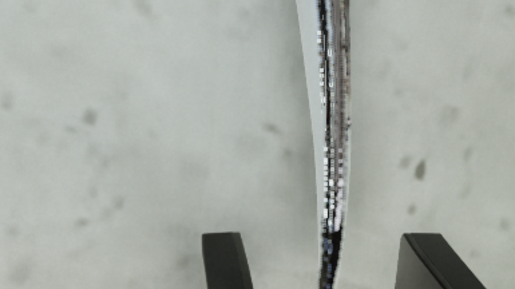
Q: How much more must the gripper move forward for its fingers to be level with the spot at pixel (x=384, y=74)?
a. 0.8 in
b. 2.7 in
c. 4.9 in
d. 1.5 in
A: a
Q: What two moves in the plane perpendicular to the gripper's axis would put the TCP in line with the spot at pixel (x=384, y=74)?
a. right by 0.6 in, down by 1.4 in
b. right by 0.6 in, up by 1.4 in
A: b
